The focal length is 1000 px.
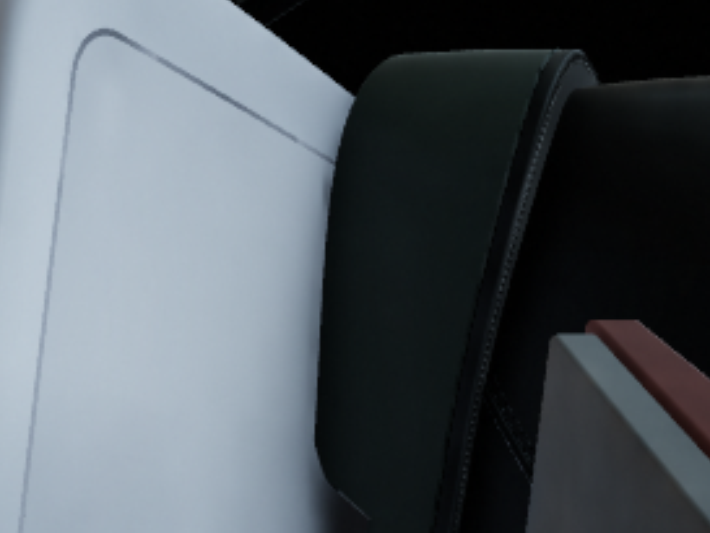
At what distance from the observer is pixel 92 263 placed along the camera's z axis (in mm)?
116

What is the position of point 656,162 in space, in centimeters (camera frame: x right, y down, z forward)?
(4.5, -1.5, 15.8)

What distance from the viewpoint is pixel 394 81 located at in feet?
0.59

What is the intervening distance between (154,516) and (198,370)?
2.1cm

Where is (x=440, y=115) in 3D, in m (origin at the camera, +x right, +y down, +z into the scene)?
(0.014, -0.025, 0.170)

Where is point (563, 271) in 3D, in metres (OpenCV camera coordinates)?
(0.032, 0.001, 0.159)

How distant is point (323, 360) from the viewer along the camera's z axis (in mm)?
170

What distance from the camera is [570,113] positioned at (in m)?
0.17

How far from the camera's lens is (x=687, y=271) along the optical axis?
0.489ft

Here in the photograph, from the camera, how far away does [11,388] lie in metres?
0.10

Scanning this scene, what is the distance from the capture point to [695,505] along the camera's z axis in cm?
5.2

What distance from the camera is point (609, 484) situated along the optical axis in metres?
0.06

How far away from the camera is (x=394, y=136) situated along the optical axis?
0.17m
